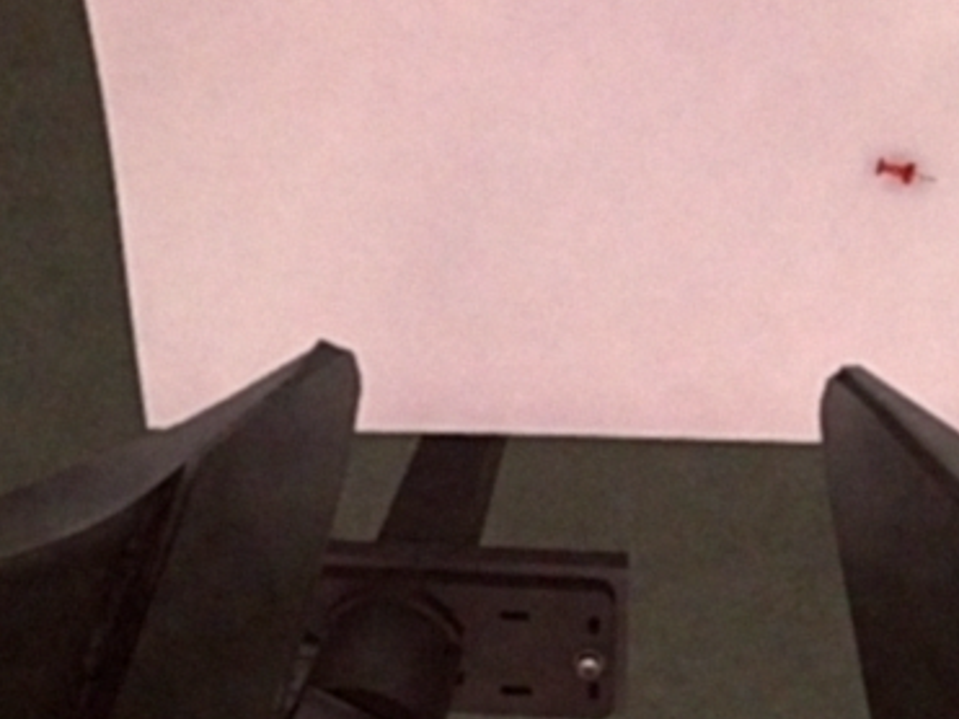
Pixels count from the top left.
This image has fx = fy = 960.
**Relative to the gripper, how far over to the left or right is the point at (x=303, y=707)?**
Left by 3.5 inches.

**After a 4.5 inches push forward along its pointing axis, is the end effector still shy of the point at (x=619, y=660)? (Y/N)**
N.

**is the point at (x=363, y=699) on the gripper's right side
(Y/N)**
N.

**Along the approach axis only, how far from the fingertips to the point at (x=303, y=707)?**
0.3 inches.

